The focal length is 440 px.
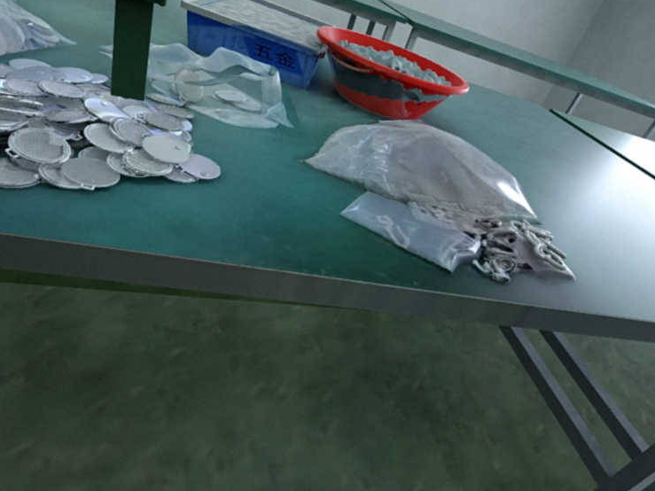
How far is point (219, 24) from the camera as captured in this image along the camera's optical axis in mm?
707

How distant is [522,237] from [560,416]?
2.966 ft

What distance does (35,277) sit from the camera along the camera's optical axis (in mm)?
1208

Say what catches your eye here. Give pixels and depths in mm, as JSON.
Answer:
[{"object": "flat bag", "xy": [451, 253], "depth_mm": 428}, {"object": "plastic bag", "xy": [448, 167], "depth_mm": 545}, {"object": "metal disc", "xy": [181, 154], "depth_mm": 416}, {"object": "container", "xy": [289, 25], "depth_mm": 868}, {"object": "red bucket", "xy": [365, 40], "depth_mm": 905}]

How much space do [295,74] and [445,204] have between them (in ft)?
1.257

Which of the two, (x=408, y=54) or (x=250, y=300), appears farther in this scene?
(x=250, y=300)

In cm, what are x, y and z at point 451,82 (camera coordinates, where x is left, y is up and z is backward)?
(-24.2, 31.6, -84.9)

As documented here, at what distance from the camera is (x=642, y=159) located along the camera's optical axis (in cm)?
129.4

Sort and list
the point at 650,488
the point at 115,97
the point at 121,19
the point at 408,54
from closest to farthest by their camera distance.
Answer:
the point at 121,19, the point at 115,97, the point at 408,54, the point at 650,488

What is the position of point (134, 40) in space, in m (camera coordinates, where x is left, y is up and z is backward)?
(0.141, 0.150, -0.322)

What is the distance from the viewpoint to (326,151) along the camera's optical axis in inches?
21.43

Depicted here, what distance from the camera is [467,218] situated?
1.658ft

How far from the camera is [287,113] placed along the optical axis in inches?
22.35

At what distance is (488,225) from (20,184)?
0.438 meters

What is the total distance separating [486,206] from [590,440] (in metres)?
0.900

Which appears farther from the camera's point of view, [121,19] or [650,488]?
[650,488]

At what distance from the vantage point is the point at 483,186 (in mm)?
553

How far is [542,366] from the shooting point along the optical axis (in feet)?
4.178
